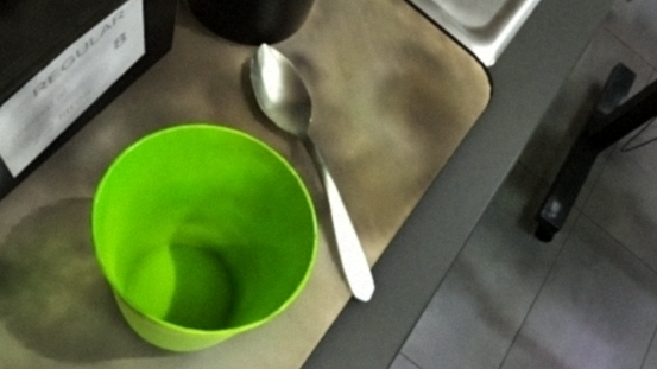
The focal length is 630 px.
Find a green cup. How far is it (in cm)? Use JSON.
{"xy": [202, 236], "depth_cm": 32.1}
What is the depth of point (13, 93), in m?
0.247
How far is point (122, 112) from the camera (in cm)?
34.0
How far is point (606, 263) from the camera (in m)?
1.533
